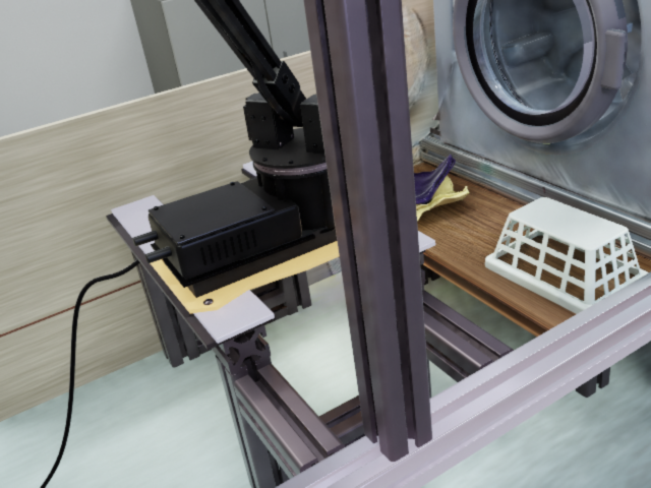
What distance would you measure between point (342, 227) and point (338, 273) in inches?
24.34

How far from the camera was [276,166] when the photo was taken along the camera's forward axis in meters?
0.608

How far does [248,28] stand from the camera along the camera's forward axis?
53.6 centimetres

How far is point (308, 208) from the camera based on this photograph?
0.632 meters

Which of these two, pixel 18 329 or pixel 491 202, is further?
pixel 491 202

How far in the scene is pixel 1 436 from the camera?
0.814 meters

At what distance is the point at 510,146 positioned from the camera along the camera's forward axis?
0.873 metres

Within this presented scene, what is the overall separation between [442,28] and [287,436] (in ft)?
2.001

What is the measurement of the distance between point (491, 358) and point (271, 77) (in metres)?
0.309

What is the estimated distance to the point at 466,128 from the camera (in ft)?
3.071

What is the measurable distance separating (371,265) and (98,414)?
1.826 ft

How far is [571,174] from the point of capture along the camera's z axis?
79.8cm

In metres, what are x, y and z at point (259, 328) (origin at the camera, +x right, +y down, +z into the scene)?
(-0.057, 0.074, 0.584)

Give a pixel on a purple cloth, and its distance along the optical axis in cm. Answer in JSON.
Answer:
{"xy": [423, 183], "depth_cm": 92.7}

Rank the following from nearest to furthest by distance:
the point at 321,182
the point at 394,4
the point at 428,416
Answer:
the point at 394,4
the point at 428,416
the point at 321,182

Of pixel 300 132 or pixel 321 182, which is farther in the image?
pixel 300 132

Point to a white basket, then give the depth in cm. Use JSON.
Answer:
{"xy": [563, 218], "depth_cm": 70.5}

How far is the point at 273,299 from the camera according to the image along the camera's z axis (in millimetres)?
929

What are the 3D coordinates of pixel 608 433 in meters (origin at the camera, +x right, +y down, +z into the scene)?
(0.294, 0.197, 0.698)
